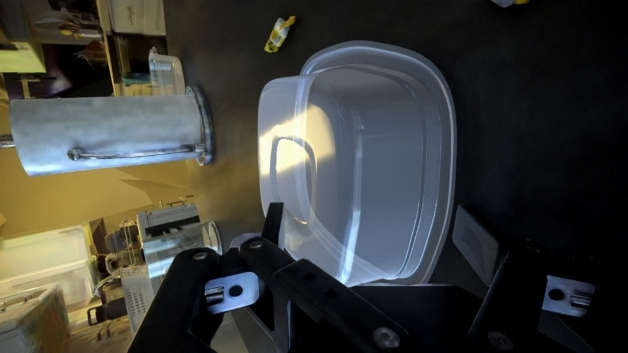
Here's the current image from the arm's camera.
Aligning the TCP with the sweet seen at (279, 26) requires a shift to the left.
On the wrist cam picture, the spot at (474, 51) is away from where the fingers aim, vertically, by 0.08m up.
For the TCP to aim directly at the spot at (324, 41), the required in-plane correction is 0.02m left and 0.09m up.
For the fingers to line up with the spot at (474, 51), the hand should shift 0.05m right.
The horizontal and vertical correction to target the spot at (241, 40) is 0.12m left and 0.10m up.
Aiming the end effector at the sweet seen at (279, 26) requires, in the camera image, a move up.
